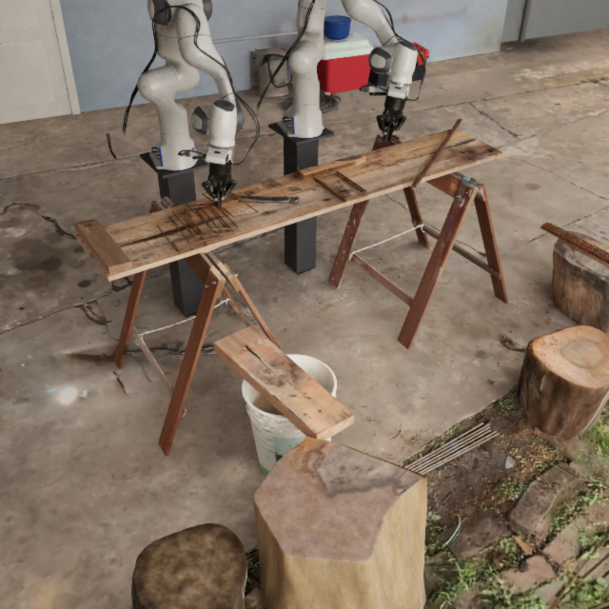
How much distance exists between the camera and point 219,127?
2.255 metres

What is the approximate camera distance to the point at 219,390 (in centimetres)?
286.8

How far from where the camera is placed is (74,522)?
2382 millimetres

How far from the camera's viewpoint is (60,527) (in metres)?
2.367

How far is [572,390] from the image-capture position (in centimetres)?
246.9

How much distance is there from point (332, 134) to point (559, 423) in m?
1.524

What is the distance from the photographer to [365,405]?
9.179 ft

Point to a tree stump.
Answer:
(572, 382)

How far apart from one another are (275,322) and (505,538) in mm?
1372

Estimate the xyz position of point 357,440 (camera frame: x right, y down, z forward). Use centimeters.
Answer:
(20.0, 51.3, 266.6)

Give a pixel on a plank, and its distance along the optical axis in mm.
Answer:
(272, 364), 2377 mm

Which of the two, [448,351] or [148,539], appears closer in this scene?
[148,539]

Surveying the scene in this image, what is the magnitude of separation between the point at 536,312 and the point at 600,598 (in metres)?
1.404

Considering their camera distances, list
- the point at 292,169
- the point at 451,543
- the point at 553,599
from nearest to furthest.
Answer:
1. the point at 553,599
2. the point at 451,543
3. the point at 292,169

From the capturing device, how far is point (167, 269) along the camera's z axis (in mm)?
3558

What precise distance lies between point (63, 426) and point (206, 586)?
1.160 m

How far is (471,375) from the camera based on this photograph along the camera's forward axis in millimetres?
2932

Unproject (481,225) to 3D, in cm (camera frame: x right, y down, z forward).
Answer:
(74.9, -33.7, 298.8)

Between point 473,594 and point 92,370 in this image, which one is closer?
point 473,594
